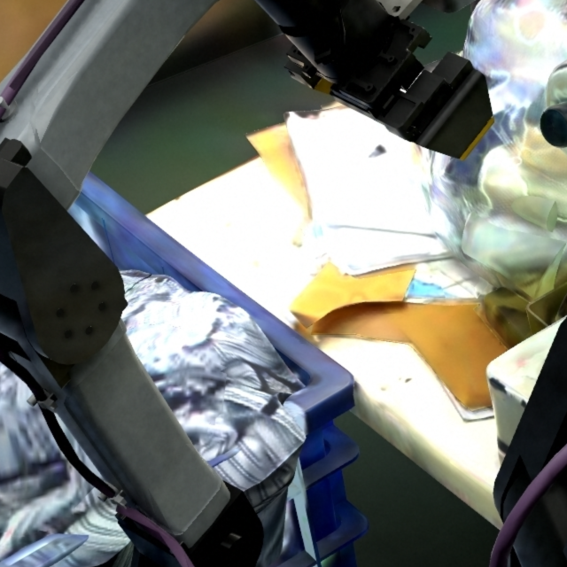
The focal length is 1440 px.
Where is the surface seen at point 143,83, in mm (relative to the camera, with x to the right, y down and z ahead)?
(-76, -109, 790)

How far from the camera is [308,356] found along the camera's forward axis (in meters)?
1.296

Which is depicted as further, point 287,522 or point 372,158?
point 372,158

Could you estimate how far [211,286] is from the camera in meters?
1.408

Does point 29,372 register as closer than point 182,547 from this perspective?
Yes

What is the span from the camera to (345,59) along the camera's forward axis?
2.988 ft

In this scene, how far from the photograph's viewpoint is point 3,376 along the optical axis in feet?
3.850

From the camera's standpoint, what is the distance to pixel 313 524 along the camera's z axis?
1.352 metres

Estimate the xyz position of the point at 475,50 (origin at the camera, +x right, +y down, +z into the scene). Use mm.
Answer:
(169, -205, 1285)

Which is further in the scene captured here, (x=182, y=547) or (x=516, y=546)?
(x=182, y=547)

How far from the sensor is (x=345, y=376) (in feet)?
4.152

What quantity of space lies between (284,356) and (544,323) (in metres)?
0.240

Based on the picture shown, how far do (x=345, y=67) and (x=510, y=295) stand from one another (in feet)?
1.427

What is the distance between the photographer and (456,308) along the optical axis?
4.327 ft

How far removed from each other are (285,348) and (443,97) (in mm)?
450

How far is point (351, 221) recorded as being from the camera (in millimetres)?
1438

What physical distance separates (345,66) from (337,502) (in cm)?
58.2
